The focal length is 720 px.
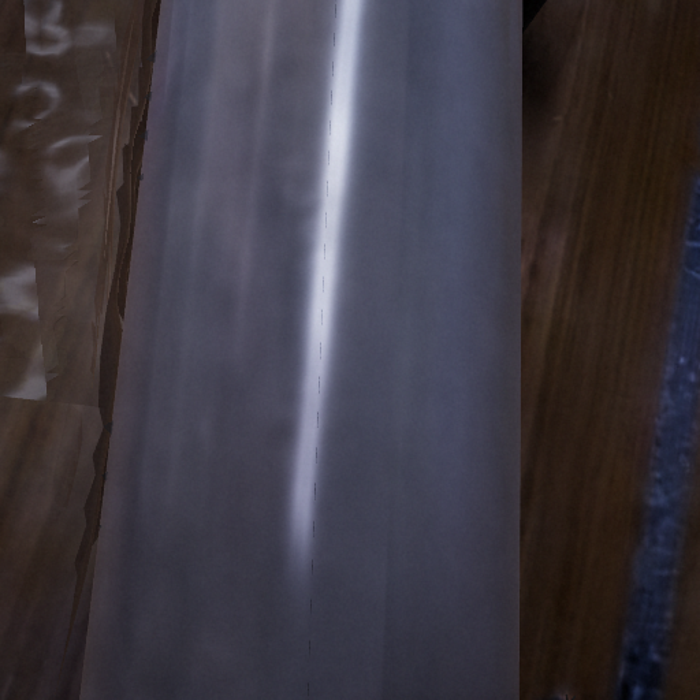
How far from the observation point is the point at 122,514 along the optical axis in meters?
0.065

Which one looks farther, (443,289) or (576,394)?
(576,394)

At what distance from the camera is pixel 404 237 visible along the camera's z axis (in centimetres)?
6.4

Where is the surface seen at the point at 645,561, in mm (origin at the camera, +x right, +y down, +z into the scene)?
(115, 82, 278)

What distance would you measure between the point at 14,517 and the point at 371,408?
215 mm

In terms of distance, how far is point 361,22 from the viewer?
0.067 metres

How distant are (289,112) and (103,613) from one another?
4.8 cm

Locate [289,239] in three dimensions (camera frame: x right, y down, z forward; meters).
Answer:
(-0.005, -0.010, 0.063)

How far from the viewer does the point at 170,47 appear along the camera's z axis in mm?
75

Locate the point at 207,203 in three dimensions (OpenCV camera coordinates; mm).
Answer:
(-13, -14, 66)

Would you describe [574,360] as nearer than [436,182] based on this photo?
No

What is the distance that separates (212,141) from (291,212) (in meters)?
0.012

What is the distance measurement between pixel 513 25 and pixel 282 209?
0.037m

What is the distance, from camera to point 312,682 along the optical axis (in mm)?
55

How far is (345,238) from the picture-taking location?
6.3 centimetres

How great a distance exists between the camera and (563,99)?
0.309 m

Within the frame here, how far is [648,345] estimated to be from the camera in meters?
0.296

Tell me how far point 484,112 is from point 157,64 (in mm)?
36

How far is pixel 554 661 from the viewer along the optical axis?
26.4 centimetres

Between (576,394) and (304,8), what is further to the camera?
(576,394)

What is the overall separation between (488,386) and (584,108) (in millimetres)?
280
